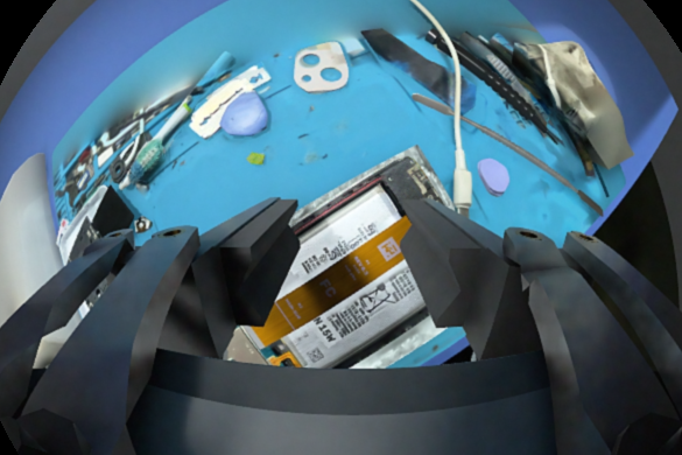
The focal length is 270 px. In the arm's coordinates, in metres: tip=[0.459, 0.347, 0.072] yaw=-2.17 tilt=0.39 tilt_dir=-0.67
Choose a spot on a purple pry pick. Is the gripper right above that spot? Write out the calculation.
Purple pry pick: at (499, 175)
Where the gripper would land: (349, 226)
Offset right in the image ~ 0.087 m
Offset up in the image ~ 0.033 m
Image right, in the arm's axes = (cos(yaw), sin(yaw)) = (cos(-2.17), sin(-2.17)) = (-0.564, -0.826)
Image up, in the arm's axes = (-sin(yaw), cos(yaw)) = (0.826, -0.564)
Move = offset right * image right + offset up * image up = 0.087 * (-0.564, -0.826) + 0.033 * (0.826, -0.564) = (-0.022, -0.090) m
New position = tip + move = (0.459, 0.347) + (-0.022, -0.090) = (0.437, 0.257) m
Length of the move = sqrt((-0.022)**2 + (-0.090)**2) = 0.093 m
Lined up (within 0.02 m)? 0.093 >= 0.02, so no
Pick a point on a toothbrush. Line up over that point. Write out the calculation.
Toothbrush: at (156, 154)
Where the gripper would land: (349, 226)
Offset right in the image ~ -0.112 m
Offset up in the image ~ 0.043 m
Image right, in the arm's axes = (cos(yaw), sin(yaw)) = (cos(-2.17), sin(-2.17)) = (-0.564, -0.826)
Image up, in the arm's axes = (-sin(yaw), cos(yaw)) = (0.826, -0.564)
Move = offset right * image right + offset up * image up = -0.112 * (-0.564, -0.826) + 0.043 * (0.826, -0.564) = (0.099, 0.068) m
New position = tip + move = (0.459, 0.347) + (0.099, 0.068) = (0.558, 0.415) m
Length of the move = sqrt(0.099**2 + 0.068**2) = 0.120 m
Lined up before moving (within 0.02 m)? 0.120 >= 0.02, so no
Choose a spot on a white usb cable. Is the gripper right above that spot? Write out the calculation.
White usb cable: at (465, 180)
Where the gripper would land: (349, 226)
Offset right in the image ~ 0.062 m
Offset up in the image ~ 0.026 m
Image right, in the arm's axes = (cos(yaw), sin(yaw)) = (cos(-2.17), sin(-2.17)) = (-0.564, -0.826)
Image up, in the arm's axes = (-sin(yaw), cos(yaw)) = (0.826, -0.564)
Move = offset right * image right + offset up * image up = 0.062 * (-0.564, -0.826) + 0.026 * (0.826, -0.564) = (-0.013, -0.066) m
New position = tip + move = (0.459, 0.347) + (-0.013, -0.066) = (0.446, 0.281) m
Length of the move = sqrt((-0.013)**2 + (-0.066)**2) = 0.067 m
Lined up (within 0.02 m)? 0.067 >= 0.02, so no
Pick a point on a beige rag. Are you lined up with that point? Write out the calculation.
Beige rag: at (559, 60)
Where the gripper would land: (349, 226)
Offset right in the image ~ 0.141 m
Offset up in the image ~ 0.120 m
Image right, in the arm's axes = (cos(yaw), sin(yaw)) = (cos(-2.17), sin(-2.17)) = (-0.564, -0.826)
Image up, in the arm's axes = (-sin(yaw), cos(yaw)) = (0.826, -0.564)
Move = offset right * image right + offset up * image up = 0.141 * (-0.564, -0.826) + 0.120 * (0.826, -0.564) = (0.020, -0.184) m
New position = tip + move = (0.459, 0.347) + (0.020, -0.184) = (0.479, 0.163) m
Length of the move = sqrt(0.020**2 + (-0.184)**2) = 0.185 m
Lined up (within 0.02 m)? 0.185 >= 0.02, so no
